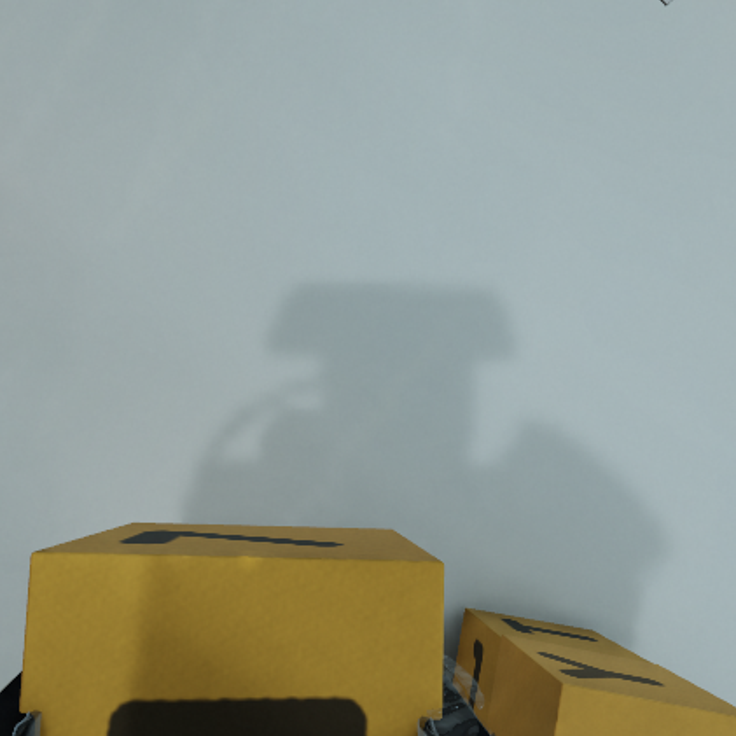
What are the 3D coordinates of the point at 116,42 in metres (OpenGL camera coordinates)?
(-0.099, 0.127, -0.277)

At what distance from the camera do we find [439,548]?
0.262 meters

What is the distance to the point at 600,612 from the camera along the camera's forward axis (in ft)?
0.868

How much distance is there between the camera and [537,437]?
0.891 ft

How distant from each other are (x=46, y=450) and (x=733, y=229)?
11.03 inches

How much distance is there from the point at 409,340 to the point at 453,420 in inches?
1.38

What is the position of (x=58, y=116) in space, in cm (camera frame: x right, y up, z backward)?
(-11.9, 9.7, -27.1)

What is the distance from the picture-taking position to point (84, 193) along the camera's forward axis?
26.8 cm

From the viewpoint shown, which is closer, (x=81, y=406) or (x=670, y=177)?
(x=81, y=406)

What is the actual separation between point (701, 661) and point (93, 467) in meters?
0.238

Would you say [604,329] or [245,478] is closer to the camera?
[245,478]

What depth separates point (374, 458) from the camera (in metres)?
0.264

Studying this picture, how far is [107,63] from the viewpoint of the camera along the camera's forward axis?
0.905ft

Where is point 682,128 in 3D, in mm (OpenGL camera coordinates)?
(127, 97, -295)

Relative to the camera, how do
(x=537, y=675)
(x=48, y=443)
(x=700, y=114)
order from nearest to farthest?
(x=537, y=675) → (x=48, y=443) → (x=700, y=114)

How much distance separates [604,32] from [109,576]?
299mm

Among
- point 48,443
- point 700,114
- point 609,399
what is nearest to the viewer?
point 48,443

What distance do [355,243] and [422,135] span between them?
0.170 ft

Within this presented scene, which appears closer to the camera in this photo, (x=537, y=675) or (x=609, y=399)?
(x=537, y=675)

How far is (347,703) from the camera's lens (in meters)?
0.081

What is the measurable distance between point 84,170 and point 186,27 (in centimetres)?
7.0

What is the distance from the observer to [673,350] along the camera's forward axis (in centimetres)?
28.2

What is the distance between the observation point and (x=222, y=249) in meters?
0.270
